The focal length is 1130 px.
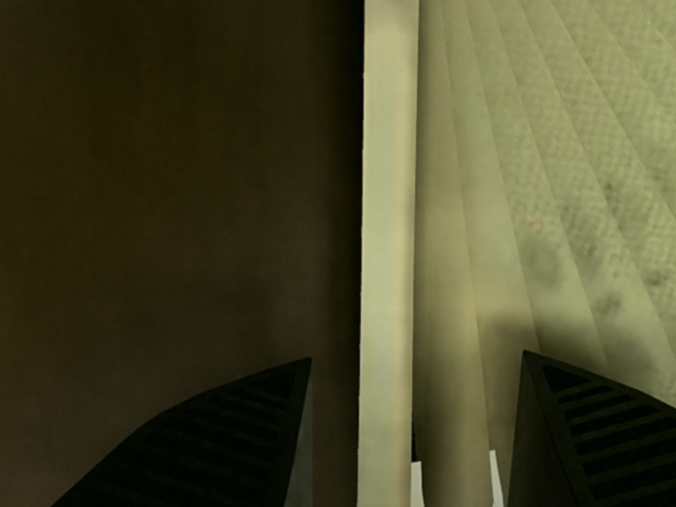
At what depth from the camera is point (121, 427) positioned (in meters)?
0.169

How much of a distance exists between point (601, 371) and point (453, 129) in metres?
0.036

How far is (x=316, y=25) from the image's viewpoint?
0.476 feet

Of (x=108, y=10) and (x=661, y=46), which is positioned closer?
(x=661, y=46)

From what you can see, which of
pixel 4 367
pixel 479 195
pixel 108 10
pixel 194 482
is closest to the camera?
pixel 194 482

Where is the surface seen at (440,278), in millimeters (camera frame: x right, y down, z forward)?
(12, 3, 128)

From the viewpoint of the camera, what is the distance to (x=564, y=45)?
11.8cm

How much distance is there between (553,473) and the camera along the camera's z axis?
0.102m

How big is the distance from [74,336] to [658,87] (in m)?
0.089

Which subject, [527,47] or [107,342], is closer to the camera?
[527,47]

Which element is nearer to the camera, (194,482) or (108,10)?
(194,482)

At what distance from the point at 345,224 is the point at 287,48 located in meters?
0.025

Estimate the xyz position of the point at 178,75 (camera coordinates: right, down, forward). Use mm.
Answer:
(-21, -23, 149)

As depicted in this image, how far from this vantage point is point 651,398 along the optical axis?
109mm

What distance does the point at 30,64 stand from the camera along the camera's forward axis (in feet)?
0.495

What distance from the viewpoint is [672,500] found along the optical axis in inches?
3.79

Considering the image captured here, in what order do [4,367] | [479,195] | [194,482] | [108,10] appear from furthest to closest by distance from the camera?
[4,367]
[108,10]
[479,195]
[194,482]

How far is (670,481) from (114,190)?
0.088m

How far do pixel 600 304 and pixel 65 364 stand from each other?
7.9 cm

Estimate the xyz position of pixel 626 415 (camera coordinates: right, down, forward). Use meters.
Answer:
(0.028, 0.015, 0.107)

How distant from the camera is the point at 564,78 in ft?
0.393

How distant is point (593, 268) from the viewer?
129mm
